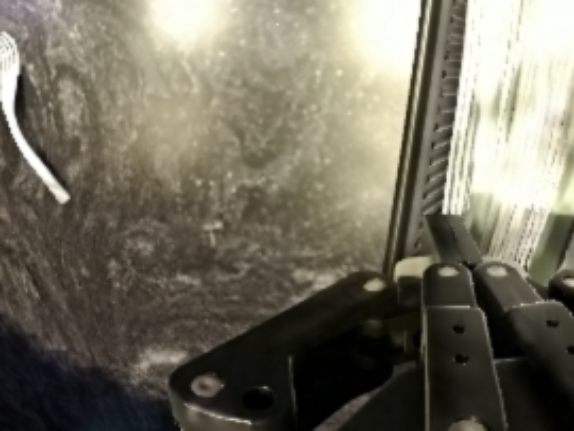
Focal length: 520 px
Report the depth value at pixel x=220, y=245. A rough figure will do.
~32 centimeters.
How much is the distance from pixel x=56, y=185 to pixel x=26, y=398? A rough figure will do.
~28 centimeters.
depth from camera for pixel x=513, y=35
A rough figure will do.
~18 centimeters.
Next: depth of pixel x=122, y=279 minus depth of pixel x=281, y=345. A rough figure will do.
~27 centimeters.
